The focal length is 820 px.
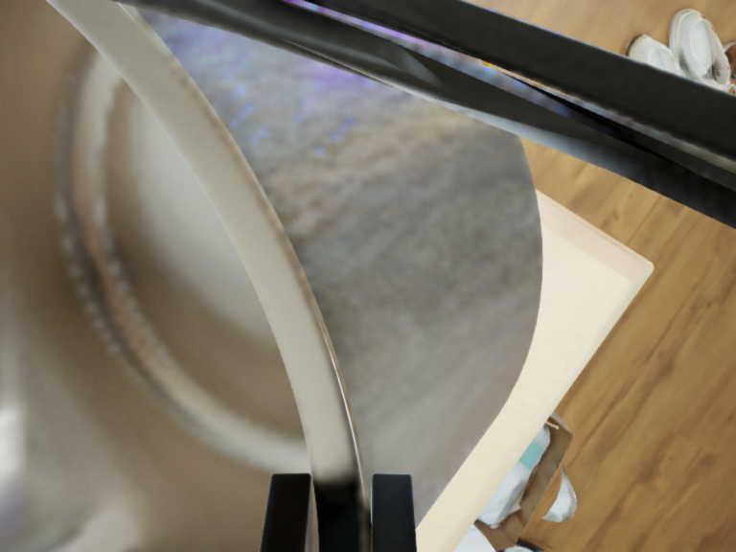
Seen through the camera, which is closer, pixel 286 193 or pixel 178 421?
pixel 286 193

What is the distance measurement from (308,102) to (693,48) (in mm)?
1540

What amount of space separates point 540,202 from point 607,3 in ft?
3.006

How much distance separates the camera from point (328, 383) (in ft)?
0.434

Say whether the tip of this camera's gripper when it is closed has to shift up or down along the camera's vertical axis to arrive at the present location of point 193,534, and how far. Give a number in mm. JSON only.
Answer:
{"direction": "down", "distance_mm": 53}

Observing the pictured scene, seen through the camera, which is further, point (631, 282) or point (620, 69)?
point (631, 282)

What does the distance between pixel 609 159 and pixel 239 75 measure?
10.1 centimetres

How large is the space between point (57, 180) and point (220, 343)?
100mm

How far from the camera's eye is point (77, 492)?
319 mm

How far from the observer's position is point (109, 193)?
0.359 meters

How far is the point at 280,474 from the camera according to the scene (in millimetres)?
152

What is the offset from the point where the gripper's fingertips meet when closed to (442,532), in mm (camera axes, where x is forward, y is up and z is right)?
(679, -215, 81)

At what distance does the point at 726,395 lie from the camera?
6.311 feet

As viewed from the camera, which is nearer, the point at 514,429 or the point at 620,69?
the point at 620,69

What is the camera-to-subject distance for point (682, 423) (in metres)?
1.921

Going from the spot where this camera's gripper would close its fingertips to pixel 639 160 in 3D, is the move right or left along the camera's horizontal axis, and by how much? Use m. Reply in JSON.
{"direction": "right", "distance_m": 0.028}

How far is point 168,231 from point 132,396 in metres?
0.076

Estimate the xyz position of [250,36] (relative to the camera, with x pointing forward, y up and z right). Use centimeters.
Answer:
(8.4, 2.5, -1.2)

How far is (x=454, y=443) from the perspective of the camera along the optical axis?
0.699ft

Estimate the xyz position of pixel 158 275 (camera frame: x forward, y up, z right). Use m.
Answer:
(0.361, 0.000, -0.092)

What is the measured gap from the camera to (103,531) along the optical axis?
310 mm

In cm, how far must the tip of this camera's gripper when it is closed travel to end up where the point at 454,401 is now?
5.4

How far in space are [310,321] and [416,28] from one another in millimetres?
63

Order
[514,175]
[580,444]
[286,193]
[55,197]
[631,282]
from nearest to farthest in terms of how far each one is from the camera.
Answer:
1. [286,193]
2. [514,175]
3. [55,197]
4. [631,282]
5. [580,444]

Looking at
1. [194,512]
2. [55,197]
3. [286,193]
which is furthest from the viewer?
[55,197]

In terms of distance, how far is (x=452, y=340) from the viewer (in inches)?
7.71

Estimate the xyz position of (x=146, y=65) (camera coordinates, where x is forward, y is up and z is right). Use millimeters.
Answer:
(129, 33, -35)
